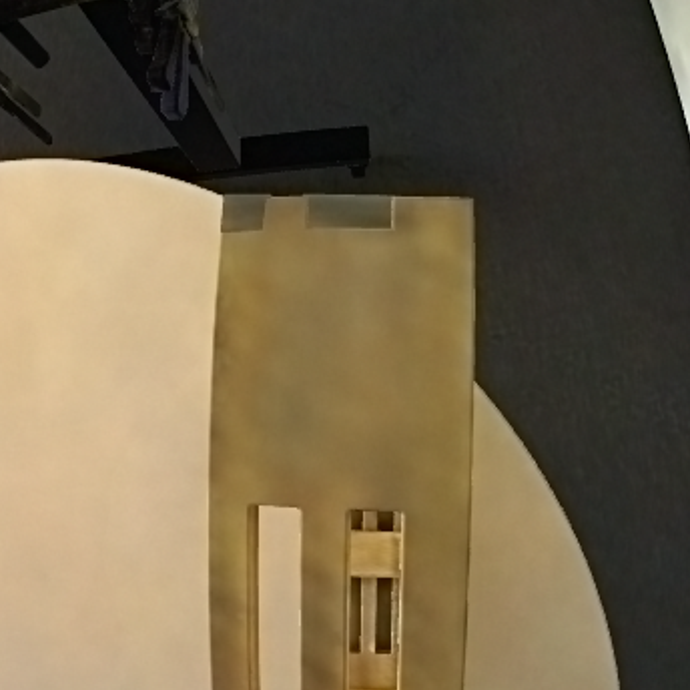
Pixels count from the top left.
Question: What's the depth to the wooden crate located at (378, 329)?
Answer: 5.0 inches

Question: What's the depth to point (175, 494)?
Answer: 16.8 inches

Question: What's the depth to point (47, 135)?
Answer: 27.6 inches

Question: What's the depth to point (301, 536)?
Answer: 4.9 inches

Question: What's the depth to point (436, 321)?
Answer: 4.9 inches

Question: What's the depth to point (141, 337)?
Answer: 17.3 inches

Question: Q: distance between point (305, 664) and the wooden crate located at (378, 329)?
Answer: 2.8 inches

